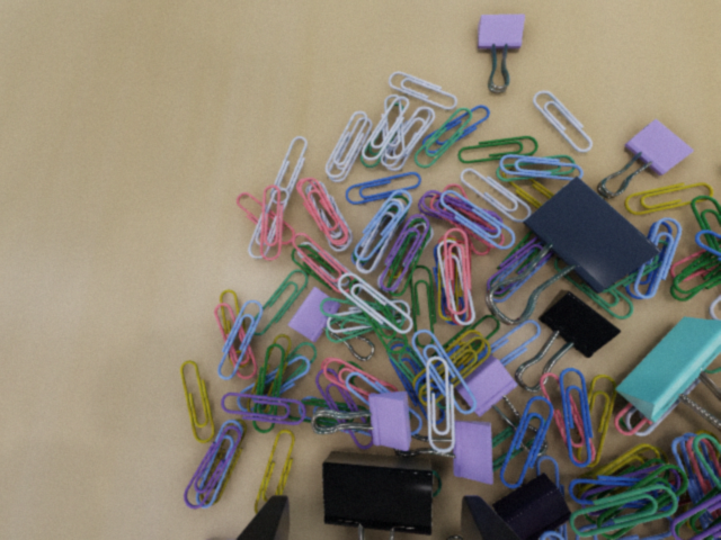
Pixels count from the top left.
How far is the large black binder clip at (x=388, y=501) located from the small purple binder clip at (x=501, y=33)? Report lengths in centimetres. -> Roughly 16.7 cm
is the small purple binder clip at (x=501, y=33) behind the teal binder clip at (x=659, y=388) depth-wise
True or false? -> True
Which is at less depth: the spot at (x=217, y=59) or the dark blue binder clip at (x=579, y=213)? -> The dark blue binder clip at (x=579, y=213)
